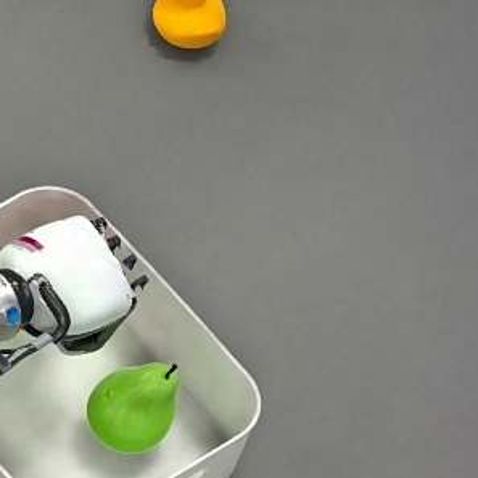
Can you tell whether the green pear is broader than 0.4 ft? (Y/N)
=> N
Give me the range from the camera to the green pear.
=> 7.7 ft
